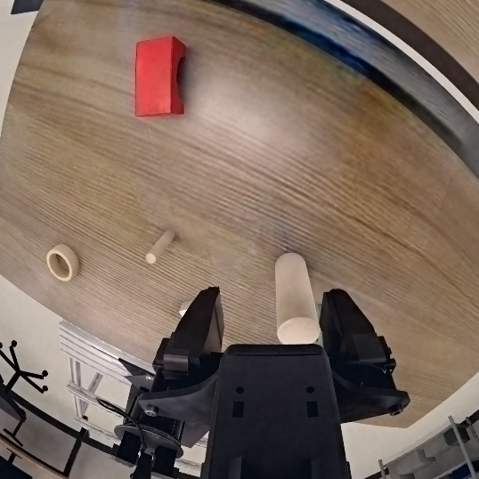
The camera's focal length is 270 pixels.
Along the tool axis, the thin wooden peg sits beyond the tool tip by 7.1 centimeters.
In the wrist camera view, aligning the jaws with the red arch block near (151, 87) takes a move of 8.5 centimeters to the left and 11.8 centimeters up.
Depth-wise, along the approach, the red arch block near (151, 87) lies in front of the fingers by 8.2 centimeters.
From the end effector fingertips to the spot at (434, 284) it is 22.4 centimeters.
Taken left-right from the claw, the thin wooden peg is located 9.1 centimeters to the left.
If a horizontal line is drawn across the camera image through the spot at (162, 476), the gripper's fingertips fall above it.
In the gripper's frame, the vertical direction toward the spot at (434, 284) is down.
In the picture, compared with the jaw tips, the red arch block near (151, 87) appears higher.
